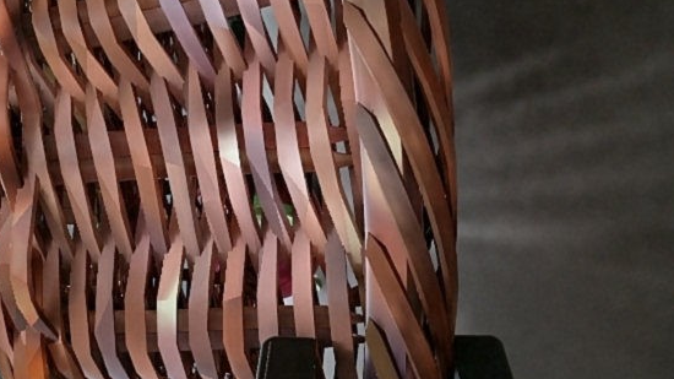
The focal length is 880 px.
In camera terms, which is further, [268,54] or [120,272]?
[120,272]

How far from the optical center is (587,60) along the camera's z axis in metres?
0.252

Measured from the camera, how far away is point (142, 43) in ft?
0.382

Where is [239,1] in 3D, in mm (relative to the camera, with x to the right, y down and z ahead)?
(-12, -24, 112)

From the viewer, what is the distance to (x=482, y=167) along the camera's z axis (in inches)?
13.37

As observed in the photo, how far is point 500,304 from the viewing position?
34.2cm

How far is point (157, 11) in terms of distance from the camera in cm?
11.8

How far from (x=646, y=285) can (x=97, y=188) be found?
0.552ft

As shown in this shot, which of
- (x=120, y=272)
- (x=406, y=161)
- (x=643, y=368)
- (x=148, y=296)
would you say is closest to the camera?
(x=406, y=161)

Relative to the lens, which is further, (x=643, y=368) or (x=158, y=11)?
(x=643, y=368)

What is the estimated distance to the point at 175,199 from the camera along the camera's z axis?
0.390 feet

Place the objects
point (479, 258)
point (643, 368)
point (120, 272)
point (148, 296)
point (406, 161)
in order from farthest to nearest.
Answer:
1. point (479, 258)
2. point (120, 272)
3. point (643, 368)
4. point (148, 296)
5. point (406, 161)

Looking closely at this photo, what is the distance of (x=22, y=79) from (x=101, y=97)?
0.011 metres

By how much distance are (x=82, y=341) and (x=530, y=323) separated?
22.0 cm

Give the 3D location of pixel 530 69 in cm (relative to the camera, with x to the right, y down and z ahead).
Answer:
(6.3, -3.9, 28.8)

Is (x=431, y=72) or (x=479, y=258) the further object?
(x=479, y=258)

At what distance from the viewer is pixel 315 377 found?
12.1 cm

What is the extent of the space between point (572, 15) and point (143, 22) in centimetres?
17.2

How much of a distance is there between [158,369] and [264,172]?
0.130ft

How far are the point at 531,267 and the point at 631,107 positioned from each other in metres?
0.091

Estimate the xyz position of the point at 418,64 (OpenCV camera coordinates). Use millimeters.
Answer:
(9, -15, 102)

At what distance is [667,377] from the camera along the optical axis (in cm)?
23.7

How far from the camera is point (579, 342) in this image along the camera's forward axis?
28.4 centimetres
